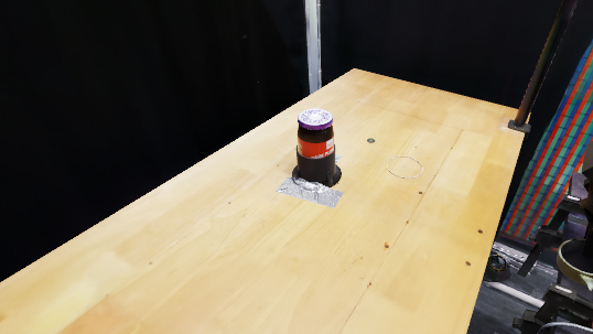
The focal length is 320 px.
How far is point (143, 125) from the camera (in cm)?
80.6
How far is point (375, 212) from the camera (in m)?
0.603
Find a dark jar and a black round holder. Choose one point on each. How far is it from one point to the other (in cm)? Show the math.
Dark jar: at (305, 141), depth ~ 60.0 cm
Black round holder: at (319, 173), depth ~ 63.7 cm
Gap in the image plane ~ 6.3 cm
Depth gap = 63.7 - 60.0 = 3.7 cm
Distance = sqrt(gap in the image plane**2 + depth gap**2) = sqrt(6.3**2 + 3.7**2) = 7.3 cm
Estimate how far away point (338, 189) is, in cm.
65.1
